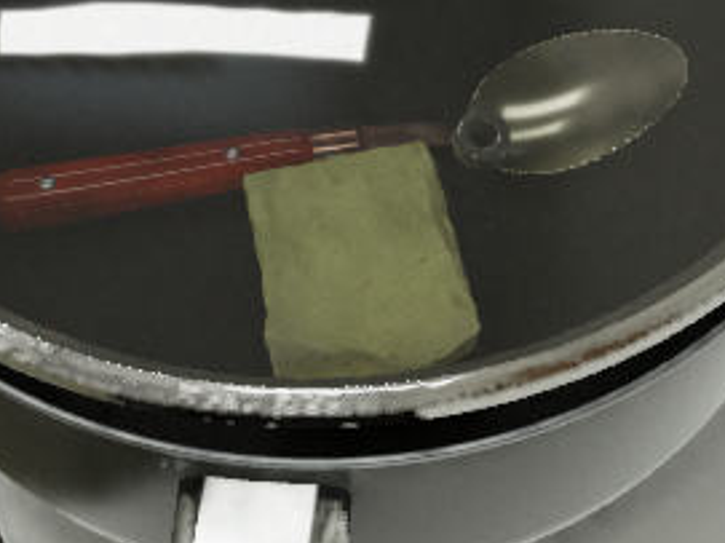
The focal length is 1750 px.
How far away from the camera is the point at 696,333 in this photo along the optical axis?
17.41 inches

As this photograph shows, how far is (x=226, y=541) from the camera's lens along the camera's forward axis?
1.077 ft

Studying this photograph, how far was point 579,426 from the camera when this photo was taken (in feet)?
1.097

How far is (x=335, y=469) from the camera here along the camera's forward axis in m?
0.326
